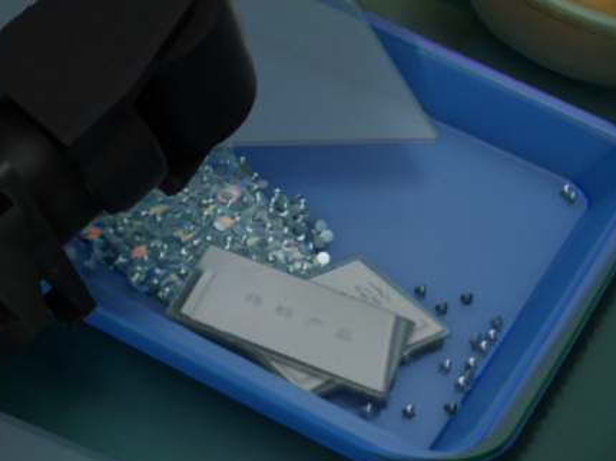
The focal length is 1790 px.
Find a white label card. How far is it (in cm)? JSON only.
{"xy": [254, 318], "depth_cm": 77.4}
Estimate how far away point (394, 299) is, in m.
0.811
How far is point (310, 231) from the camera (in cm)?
84.1
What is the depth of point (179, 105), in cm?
64.3
